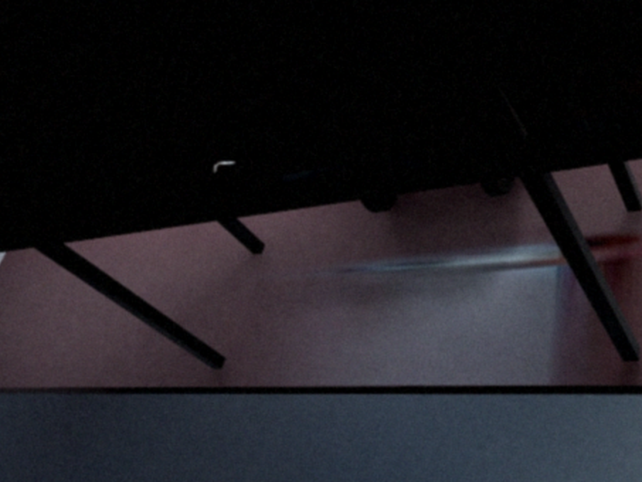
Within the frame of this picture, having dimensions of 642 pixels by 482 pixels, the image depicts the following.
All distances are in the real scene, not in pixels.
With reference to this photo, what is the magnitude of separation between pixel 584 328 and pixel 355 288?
675 millimetres

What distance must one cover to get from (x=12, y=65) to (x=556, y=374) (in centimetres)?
121.6

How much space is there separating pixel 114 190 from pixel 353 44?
68.0 cm

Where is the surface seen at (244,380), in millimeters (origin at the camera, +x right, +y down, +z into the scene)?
(-210, 388, 2113)

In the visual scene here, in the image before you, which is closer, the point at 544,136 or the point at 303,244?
the point at 544,136

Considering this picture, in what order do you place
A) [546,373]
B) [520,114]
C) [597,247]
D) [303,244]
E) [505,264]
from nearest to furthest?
[520,114]
[546,373]
[597,247]
[505,264]
[303,244]

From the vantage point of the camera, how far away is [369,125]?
1100 millimetres

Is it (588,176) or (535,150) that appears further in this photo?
(588,176)

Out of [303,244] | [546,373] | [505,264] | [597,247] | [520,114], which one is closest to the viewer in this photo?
[520,114]

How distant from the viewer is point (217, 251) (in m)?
2.51

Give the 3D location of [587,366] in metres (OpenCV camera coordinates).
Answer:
(0.581, 0.275, 1.577)

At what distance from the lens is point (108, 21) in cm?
104.7

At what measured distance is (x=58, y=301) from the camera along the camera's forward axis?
9.338 feet

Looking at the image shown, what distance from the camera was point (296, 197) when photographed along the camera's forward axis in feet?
4.04

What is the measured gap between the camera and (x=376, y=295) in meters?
2.02

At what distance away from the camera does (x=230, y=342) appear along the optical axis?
2.23 m

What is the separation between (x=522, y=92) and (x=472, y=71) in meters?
0.08

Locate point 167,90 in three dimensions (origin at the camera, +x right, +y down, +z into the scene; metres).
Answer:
(-0.229, -0.228, 1.142)

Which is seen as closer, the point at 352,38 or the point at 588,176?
the point at 352,38

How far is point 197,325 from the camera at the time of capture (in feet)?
7.72

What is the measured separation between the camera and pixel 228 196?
1.33 meters

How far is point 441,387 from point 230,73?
1.00 m

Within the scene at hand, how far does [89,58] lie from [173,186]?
324mm
